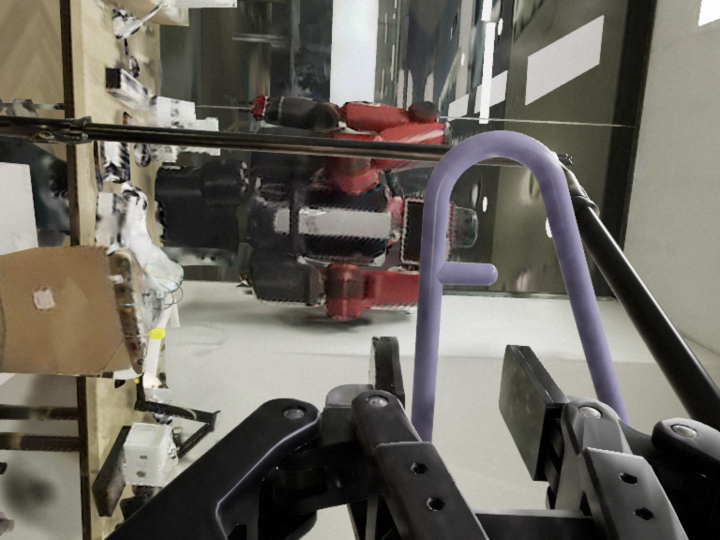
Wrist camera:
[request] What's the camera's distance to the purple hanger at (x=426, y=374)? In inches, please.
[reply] The camera is 6.4 in from the purple hanger at (x=426, y=374).
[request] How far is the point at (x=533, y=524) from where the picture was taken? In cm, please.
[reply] The depth is 9.6 cm.
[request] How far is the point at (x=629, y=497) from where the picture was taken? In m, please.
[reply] Approximately 0.093 m.
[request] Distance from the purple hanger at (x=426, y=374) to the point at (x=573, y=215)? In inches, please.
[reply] Roughly 2.3 in.
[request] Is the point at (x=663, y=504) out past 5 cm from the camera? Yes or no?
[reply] yes
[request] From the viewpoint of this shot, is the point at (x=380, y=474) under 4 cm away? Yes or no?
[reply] no
